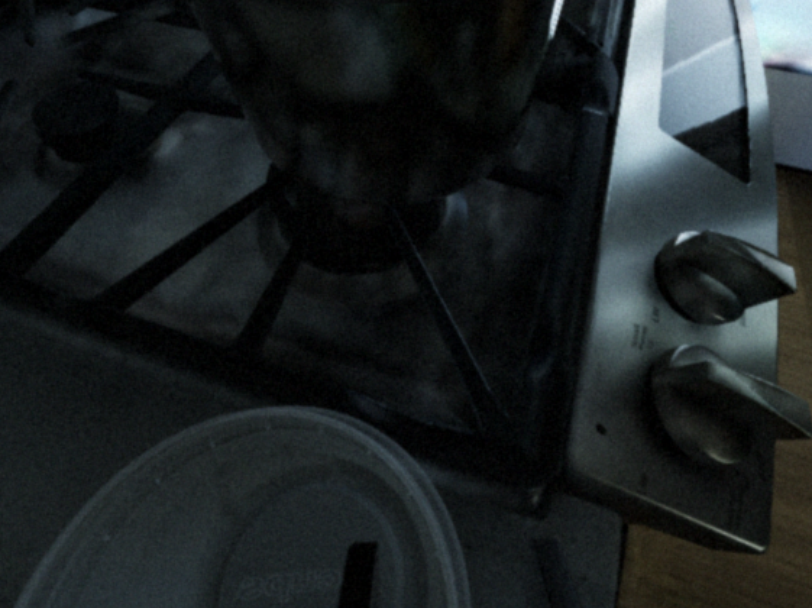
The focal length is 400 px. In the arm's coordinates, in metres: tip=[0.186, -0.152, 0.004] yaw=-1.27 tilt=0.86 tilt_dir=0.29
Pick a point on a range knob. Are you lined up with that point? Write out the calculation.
Range knob: at (705, 404)
Going straight down, the gripper lands at: (449, 555)
Offset right in the picture ≈ 0.111 m
Offset up in the picture ≈ 0.049 m
Picture right, in the arm's axes = (cos(yaw), sin(yaw)) = (cos(-1.27), sin(-1.27)) = (0.296, -0.955)
Picture up, in the arm's axes = (-sin(yaw), cos(yaw)) = (0.955, 0.296)
Move = offset right × picture right + offset up × picture up = 0.111 × (0.296, -0.955) + 0.049 × (0.955, 0.296) = (0.080, -0.092) m
Goal = tip + move = (0.186, -0.152) + (0.080, -0.092) = (0.266, -0.244) m
Length of the move = √(0.080² + (-0.092)²) = 0.122 m
Lined up (within 0.02 m)? 0.122 ≥ 0.02, so no
